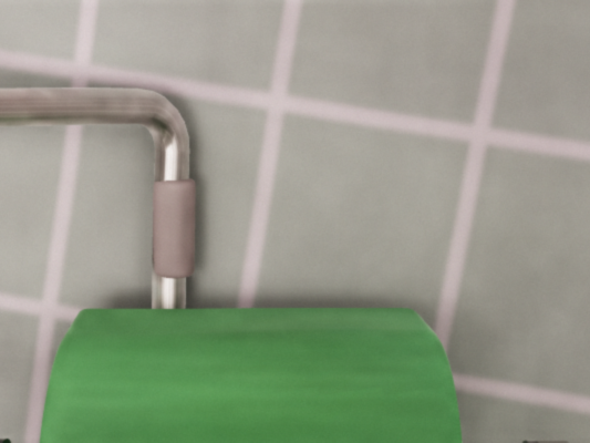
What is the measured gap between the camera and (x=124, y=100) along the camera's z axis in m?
0.145

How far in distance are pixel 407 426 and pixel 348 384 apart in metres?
0.011

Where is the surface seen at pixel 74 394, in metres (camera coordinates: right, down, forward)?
(-0.033, 0.026, 0.129)

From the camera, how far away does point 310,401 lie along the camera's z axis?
0.130m

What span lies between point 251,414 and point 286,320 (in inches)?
0.98

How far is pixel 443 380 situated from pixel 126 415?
0.162 ft

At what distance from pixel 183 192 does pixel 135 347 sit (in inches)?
1.25

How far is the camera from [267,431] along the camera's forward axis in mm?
128

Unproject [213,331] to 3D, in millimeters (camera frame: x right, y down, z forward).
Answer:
(-14, 19, 143)

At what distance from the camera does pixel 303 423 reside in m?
0.129

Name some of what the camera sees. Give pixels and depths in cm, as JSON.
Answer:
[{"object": "metal wire stand", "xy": [151, 105], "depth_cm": 14.9}]

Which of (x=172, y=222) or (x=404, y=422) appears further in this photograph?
(x=172, y=222)

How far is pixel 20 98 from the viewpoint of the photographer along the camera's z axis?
13.2 centimetres

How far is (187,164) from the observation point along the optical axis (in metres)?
0.157

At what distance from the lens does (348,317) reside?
0.502 feet

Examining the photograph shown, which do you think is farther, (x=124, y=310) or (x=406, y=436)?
(x=124, y=310)

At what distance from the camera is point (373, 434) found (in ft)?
0.423
